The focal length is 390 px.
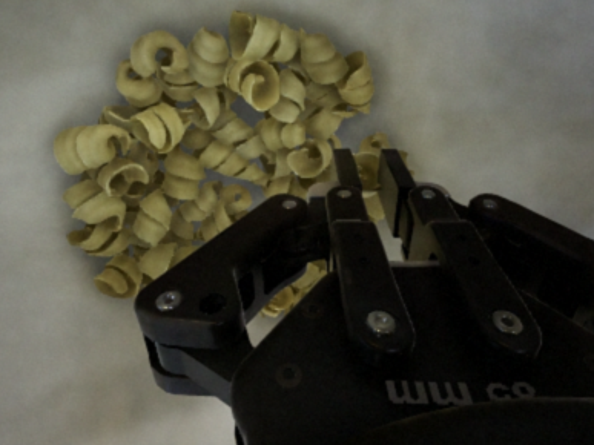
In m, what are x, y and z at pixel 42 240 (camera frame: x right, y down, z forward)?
(-0.117, 0.007, 0.188)

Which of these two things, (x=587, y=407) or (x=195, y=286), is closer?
(x=587, y=407)

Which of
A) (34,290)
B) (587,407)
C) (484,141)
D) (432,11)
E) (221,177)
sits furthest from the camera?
(221,177)

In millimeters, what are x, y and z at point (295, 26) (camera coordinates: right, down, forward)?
(0, -92, 174)

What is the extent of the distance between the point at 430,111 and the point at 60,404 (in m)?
0.215

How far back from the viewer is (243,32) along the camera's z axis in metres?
0.175

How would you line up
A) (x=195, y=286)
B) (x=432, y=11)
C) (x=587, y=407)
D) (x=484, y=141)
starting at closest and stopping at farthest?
(x=587, y=407)
(x=195, y=286)
(x=432, y=11)
(x=484, y=141)

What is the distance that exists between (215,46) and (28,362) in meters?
0.160

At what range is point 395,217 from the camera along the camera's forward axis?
141 millimetres

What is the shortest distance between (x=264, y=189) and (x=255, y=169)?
0.047 feet

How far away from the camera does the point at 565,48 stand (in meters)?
0.110

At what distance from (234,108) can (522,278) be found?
159mm

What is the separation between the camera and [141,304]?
0.088 m

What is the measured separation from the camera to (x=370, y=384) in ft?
0.244

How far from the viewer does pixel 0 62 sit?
0.133 metres

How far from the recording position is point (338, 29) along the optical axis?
168 millimetres

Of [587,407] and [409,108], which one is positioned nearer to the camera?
[587,407]

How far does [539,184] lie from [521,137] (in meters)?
0.020

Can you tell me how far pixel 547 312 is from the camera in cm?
8.8

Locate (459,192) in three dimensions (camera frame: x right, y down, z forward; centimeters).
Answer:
(8.1, -1.5, 18.8)

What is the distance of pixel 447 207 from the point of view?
0.119m

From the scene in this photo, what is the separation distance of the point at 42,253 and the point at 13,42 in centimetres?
9.7

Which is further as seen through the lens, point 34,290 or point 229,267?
point 34,290
